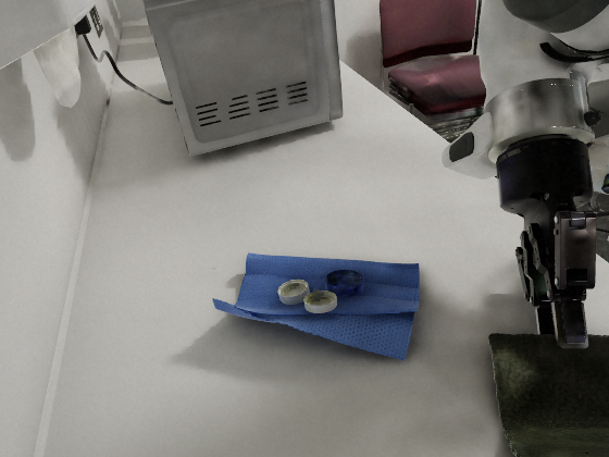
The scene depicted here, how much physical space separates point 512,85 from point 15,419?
1.657 ft

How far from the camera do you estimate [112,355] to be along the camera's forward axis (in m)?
0.488

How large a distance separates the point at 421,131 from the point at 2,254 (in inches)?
24.86

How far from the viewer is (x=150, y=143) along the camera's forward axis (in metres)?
0.932

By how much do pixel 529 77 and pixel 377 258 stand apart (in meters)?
0.241

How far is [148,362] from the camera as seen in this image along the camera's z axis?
473 millimetres

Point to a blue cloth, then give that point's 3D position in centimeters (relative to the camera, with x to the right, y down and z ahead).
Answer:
[374,330], at (6.4, 9.3, 43.7)

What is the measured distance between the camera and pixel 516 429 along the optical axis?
0.361 metres

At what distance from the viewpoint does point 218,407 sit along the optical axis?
420 mm

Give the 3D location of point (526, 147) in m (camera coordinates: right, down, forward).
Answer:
(0.189, -0.069, 0.411)

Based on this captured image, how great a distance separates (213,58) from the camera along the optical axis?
0.738m

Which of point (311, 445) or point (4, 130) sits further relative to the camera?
point (4, 130)

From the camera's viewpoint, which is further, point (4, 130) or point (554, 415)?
point (4, 130)

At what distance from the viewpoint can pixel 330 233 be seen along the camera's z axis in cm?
61.0

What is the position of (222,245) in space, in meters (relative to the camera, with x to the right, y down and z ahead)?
(-0.106, 0.022, 0.620)

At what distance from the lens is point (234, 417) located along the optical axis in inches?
16.12

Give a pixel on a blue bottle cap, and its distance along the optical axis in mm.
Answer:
(352, 287), 478 mm

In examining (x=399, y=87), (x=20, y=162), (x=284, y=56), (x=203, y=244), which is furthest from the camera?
(x=399, y=87)

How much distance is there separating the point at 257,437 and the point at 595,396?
26.8 centimetres

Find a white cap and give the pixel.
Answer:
(289, 289)
